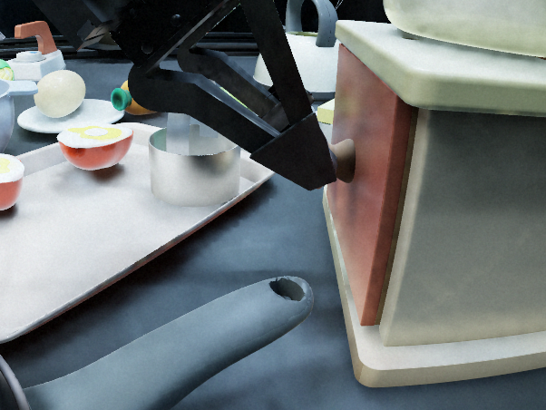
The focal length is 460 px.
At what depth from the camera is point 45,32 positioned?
0.543m

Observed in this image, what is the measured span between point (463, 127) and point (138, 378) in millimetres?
109

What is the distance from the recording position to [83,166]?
268mm

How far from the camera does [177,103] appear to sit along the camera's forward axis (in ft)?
0.450

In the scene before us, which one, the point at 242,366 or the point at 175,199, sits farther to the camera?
the point at 175,199

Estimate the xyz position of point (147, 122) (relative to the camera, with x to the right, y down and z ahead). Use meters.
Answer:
(-0.115, -0.074, 0.401)

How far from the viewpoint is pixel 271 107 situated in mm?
209

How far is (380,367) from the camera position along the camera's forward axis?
14.8cm

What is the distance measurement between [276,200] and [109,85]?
341 millimetres

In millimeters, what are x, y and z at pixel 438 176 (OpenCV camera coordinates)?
(47, -7, 126)

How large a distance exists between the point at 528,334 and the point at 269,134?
0.418ft

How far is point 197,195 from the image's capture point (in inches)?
10.07

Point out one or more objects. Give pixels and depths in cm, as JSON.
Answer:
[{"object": "egg", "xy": [58, 96], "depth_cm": 36.2}, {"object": "halved red toy", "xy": [86, 137], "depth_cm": 27.3}]

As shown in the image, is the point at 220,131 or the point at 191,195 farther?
the point at 191,195

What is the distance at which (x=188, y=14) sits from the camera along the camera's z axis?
0.394ft

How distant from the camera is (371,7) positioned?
80.1 cm

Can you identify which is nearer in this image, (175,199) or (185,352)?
(185,352)

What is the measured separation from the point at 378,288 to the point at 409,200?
0.126ft
